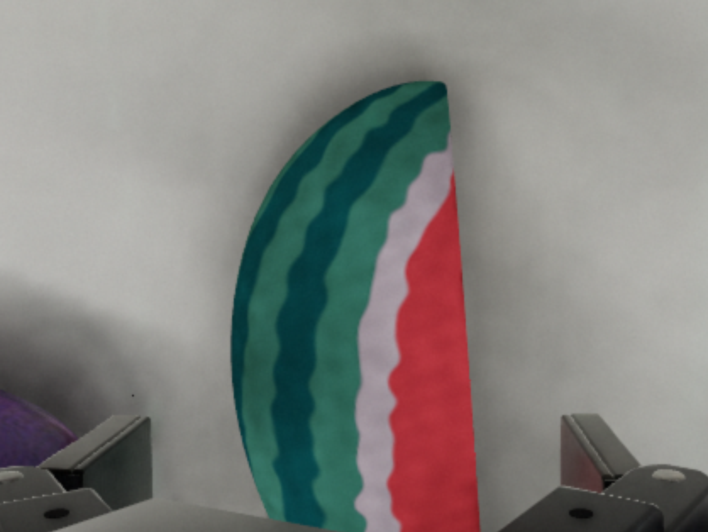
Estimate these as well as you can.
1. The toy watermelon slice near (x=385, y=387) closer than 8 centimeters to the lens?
no
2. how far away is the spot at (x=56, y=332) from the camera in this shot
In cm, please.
Depth: 22.4 centimeters.
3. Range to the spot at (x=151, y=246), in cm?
It's roughly 21.6 centimeters from the lens.
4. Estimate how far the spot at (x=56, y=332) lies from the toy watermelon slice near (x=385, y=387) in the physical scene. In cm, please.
Around 8.7 centimeters.
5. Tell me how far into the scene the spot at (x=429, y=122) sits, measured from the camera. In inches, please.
I'd estimate 7.1 inches.
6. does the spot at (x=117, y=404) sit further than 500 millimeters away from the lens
no
